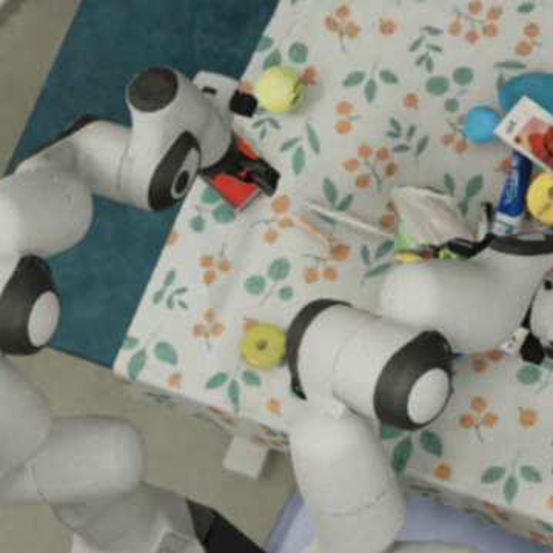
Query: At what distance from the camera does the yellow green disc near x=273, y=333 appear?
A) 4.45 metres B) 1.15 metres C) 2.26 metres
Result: A)
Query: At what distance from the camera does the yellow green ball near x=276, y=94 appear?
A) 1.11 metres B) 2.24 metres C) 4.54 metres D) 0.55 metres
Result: C)
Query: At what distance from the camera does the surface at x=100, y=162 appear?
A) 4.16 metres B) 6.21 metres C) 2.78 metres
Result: A)
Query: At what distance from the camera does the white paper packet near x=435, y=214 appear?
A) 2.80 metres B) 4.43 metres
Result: B)
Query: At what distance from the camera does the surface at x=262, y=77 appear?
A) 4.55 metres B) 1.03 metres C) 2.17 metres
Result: A)
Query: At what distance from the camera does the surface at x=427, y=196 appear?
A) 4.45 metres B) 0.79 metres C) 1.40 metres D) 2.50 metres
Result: A)
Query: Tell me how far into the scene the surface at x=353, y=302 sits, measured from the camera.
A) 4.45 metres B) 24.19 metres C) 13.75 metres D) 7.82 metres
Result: A)
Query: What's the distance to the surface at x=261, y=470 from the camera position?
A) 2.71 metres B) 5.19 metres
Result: B)
